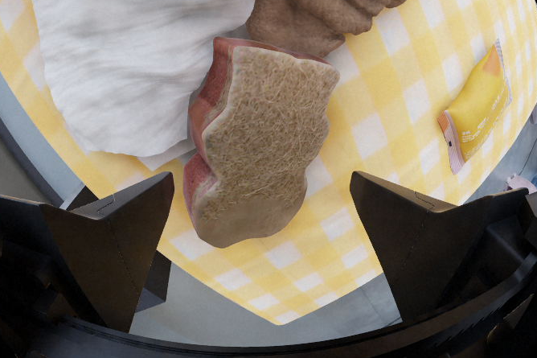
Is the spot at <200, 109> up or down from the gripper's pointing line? up
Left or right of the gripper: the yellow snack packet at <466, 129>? right
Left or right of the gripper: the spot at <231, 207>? left
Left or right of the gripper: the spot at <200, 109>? left
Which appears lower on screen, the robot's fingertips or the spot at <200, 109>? the robot's fingertips
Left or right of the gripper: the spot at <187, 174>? left
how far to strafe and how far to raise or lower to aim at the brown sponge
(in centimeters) right 0.2 cm, up 2.8 cm
